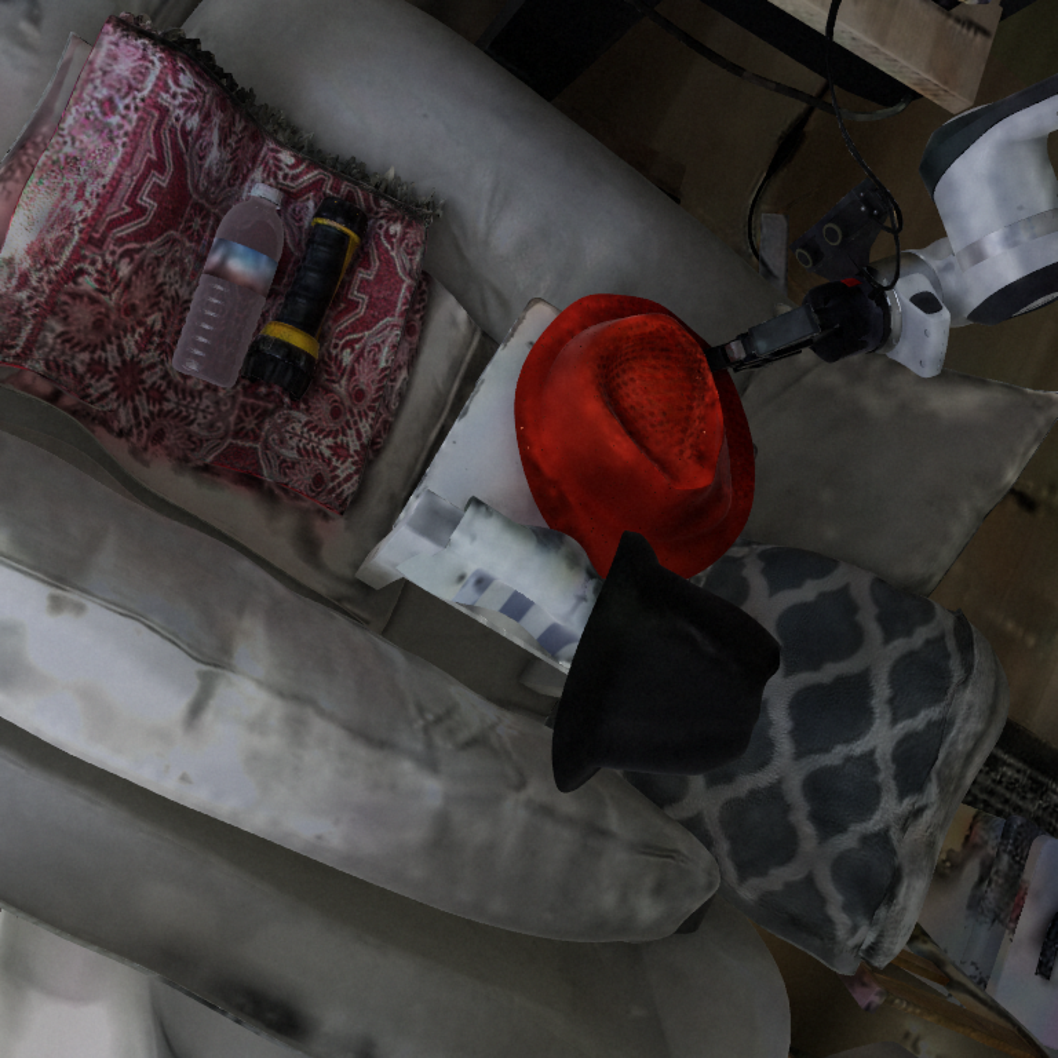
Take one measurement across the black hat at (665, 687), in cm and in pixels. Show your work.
Actual span ≈ 13.6 cm
Edge pixels: (575, 653), (756, 723)
Span in pixels = √((756 - 575)² + (723 - 653)²) = 194 px
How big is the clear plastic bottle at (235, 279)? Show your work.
Actual span ≈ 18.4 cm
Edge pixels: (201, 378), (264, 199)
Span in pixels = √((264 - 201)² + (378 - 199)²) = 190 px
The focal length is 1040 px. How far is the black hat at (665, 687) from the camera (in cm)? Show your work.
Distance = focal length · actual span / span in pixels = 1040 · 13.6 / 194 = 72.9 cm
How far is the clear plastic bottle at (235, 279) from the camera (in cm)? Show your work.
Distance = focal length · actual span / span in pixels = 1040 · 18.4 / 190 = 100.7 cm
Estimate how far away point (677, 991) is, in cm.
110.0
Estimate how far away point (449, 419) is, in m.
1.170
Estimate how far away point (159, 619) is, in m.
0.780
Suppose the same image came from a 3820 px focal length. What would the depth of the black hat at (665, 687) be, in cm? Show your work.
Distance = focal length · actual span / span in pixels = 3820 · 13.6 / 194 = 267.8 cm
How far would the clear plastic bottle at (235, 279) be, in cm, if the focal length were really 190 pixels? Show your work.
Distance = focal length · actual span / span in pixels = 190 · 18.4 / 190 = 18.4 cm
